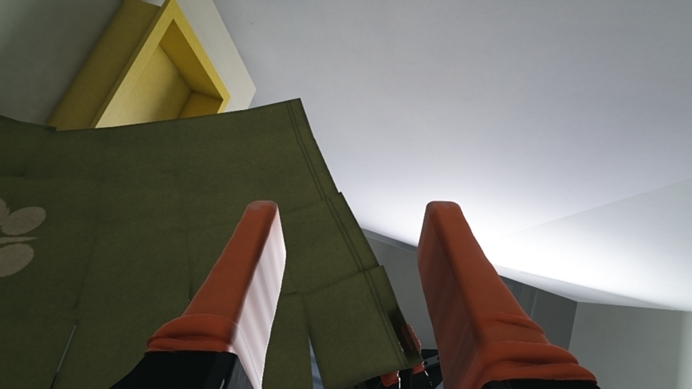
1. How far into the scene is the spot at (684, 237), counting from the camera?
A: 231.3 inches B: 43.1 inches C: 132.1 inches D: 75.5 inches
B
2. What's the depth of the spot at (593, 170) in this frame?
A: 14.6 inches B: 22.8 inches C: 35.6 inches
C
3. Could you estimate how far the spot at (180, 263) is from the camera?
A: 12.4 inches B: 2.3 inches C: 4.0 inches D: 7.1 inches
A
